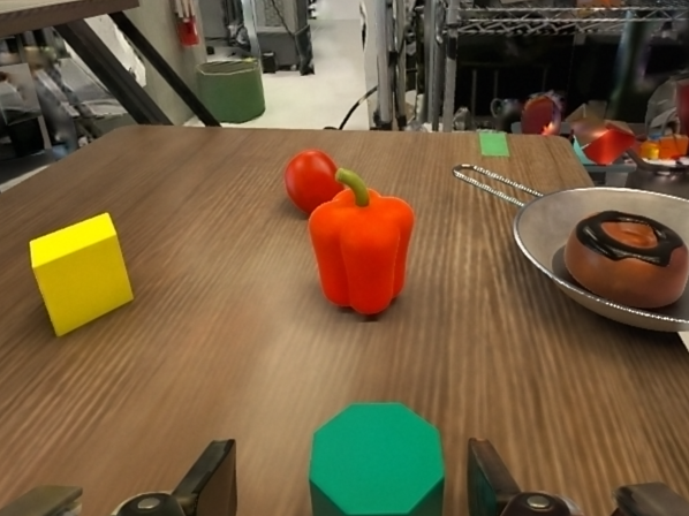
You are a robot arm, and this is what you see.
How much more must the gripper move forward for its fingers to be level with the bell pepper (centimeters)?
roughly 9.0 cm
To point the jaws dead-on at the bell pepper, how much should they move horizontally and vertically in the gripper's own frame (centimeters)?
left by 0.4 cm, then up by 5.2 cm
How far off is the yellow block located at (67,273) from the fingertips in each gripper direction (centimeters)?
left by 13.8 cm, then up by 5.1 cm, then forward by 9.1 cm
